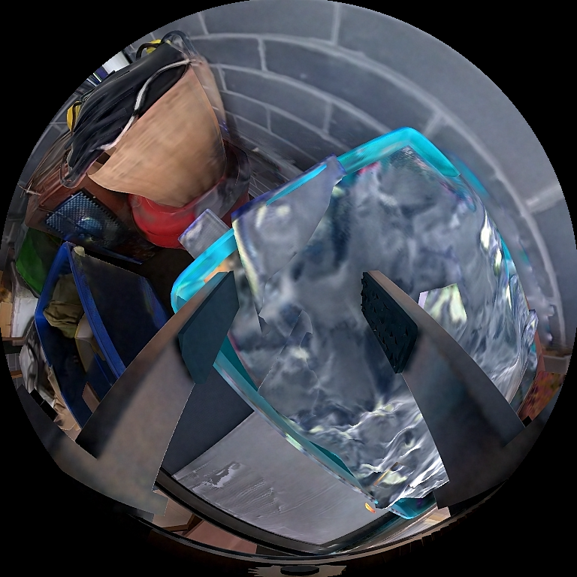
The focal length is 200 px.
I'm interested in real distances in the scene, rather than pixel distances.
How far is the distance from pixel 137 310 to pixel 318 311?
26.93 inches

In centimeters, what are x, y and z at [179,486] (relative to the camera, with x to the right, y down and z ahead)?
(-13.4, 24.4, 13.3)

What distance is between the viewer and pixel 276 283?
0.10 m

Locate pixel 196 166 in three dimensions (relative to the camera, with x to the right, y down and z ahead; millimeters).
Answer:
(-172, -228, 299)

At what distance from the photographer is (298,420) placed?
9.2 centimetres

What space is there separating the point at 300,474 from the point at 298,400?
0.422 ft

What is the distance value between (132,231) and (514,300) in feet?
2.84

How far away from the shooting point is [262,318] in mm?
99

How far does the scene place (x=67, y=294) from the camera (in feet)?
1.33

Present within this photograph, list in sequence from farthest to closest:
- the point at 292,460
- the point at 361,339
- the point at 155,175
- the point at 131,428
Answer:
the point at 155,175 → the point at 292,460 → the point at 361,339 → the point at 131,428

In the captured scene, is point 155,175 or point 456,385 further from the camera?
point 155,175

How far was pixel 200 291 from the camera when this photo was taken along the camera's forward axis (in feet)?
0.24

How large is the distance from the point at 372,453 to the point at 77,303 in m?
0.96

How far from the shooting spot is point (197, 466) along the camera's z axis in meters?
0.14

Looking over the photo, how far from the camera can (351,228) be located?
3.63 inches

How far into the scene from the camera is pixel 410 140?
0.11 meters

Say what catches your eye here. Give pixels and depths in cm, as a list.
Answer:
- tan container [164,143]: 19.5 cm

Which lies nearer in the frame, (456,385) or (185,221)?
(456,385)
